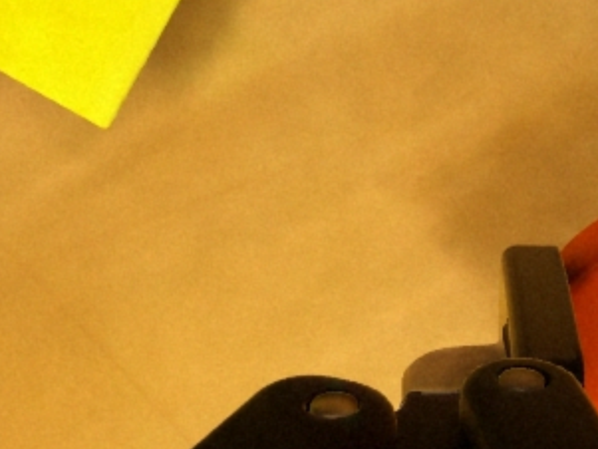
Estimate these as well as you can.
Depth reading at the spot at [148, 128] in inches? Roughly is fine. 9 inches
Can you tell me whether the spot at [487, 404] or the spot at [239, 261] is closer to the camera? The spot at [487, 404]
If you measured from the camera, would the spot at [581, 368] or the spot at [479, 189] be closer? The spot at [581, 368]
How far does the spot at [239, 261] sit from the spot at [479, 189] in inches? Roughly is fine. 2 inches
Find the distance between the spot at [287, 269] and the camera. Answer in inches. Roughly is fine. 10 inches
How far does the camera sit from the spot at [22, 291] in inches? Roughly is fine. 10 inches
